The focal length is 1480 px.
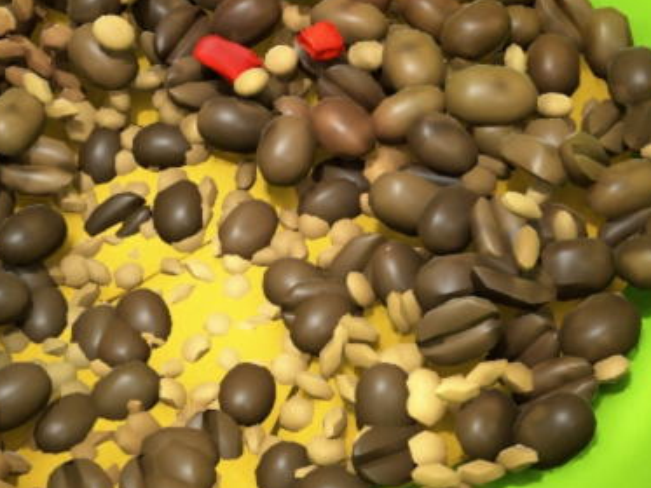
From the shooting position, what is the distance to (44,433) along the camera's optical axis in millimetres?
183

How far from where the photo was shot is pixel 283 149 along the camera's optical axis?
0.20 meters

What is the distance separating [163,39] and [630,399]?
3.25 inches

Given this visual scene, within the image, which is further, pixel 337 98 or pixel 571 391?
pixel 337 98

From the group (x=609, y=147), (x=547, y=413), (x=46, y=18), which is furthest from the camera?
(x=46, y=18)

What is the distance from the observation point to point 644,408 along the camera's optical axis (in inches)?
6.83

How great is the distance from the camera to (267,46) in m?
0.22

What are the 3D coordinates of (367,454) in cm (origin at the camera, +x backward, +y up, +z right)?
(-17.7, -2.5, 0.5)

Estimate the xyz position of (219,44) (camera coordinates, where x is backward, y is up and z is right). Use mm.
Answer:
(-204, 28, -15)

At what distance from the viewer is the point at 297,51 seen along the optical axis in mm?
208

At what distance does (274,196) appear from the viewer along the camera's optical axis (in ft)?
0.67

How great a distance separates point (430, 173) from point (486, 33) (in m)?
0.02

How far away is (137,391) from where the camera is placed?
186 millimetres

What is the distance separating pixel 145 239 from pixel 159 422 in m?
0.03

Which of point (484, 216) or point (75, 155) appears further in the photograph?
point (75, 155)

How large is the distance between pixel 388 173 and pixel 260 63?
0.03 meters

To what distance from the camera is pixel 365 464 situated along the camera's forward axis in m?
0.18

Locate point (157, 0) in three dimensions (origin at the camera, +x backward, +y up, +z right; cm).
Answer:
(-21.5, 3.5, -2.4)

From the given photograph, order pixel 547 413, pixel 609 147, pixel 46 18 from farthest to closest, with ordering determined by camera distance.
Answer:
pixel 46 18 → pixel 609 147 → pixel 547 413

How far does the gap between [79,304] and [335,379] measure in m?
0.04

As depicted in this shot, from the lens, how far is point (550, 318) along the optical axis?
0.18 m

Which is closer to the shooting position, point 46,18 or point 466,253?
point 466,253
